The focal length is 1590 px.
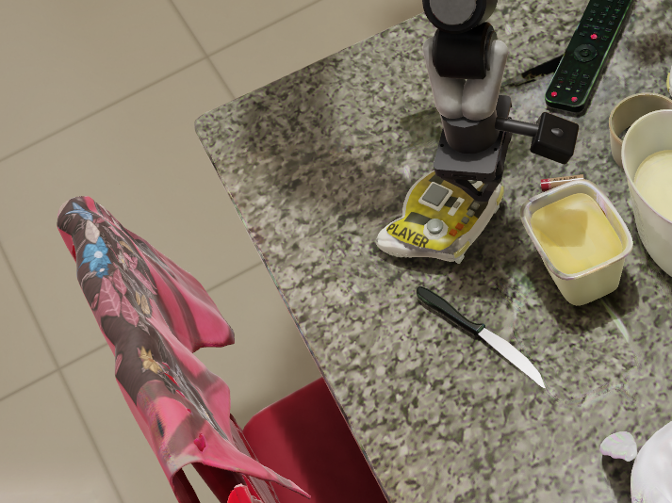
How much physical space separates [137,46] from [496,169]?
1.612 metres

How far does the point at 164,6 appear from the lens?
3.182 meters

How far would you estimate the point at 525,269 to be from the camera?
1.772 metres

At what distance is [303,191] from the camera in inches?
74.79

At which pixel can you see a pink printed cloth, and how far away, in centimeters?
(119, 276), 164.1 centimeters

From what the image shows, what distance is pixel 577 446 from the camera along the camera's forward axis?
1632mm

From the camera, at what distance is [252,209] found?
1.899m

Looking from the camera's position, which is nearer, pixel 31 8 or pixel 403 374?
pixel 403 374

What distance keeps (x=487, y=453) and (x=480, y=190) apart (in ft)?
1.037

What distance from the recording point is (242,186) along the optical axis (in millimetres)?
1923

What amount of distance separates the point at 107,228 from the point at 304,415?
1.508 feet

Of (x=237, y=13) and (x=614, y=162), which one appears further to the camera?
(x=237, y=13)

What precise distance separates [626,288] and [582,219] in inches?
3.56

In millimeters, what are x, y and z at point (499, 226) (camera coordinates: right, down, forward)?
(187, -29, 1813)

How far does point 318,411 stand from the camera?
2.027 metres

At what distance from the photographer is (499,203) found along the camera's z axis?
6.009 ft

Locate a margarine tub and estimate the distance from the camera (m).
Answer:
[571,248], 1.708 m

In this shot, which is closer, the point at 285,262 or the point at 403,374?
the point at 403,374

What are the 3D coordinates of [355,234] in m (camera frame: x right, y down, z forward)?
(0.023, -0.020, 1.847)
